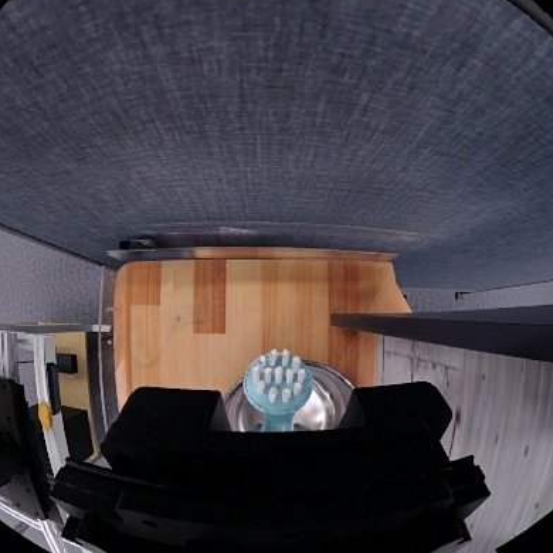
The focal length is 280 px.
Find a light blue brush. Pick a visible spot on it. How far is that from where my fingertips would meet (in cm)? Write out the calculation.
Where the fingertips would meet: at (276, 428), depth ≈ 15.3 cm
Light blue brush: at (285, 379), depth ≈ 15.9 cm
Ahead = object depth - fingertip depth = 15.9 - 15.3 = 0.6 cm
Right of the fingertips ≈ 0.6 cm
Down from the fingertips ≈ -3.0 cm
Distance = sqrt(ahead^2 + right^2 + down^2) = sqrt(0.6^2 + 0.6^2 + (-3.0)^2) = 3.1 cm
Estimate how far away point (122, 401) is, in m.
0.23
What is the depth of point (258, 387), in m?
0.14
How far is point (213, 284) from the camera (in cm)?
23.6
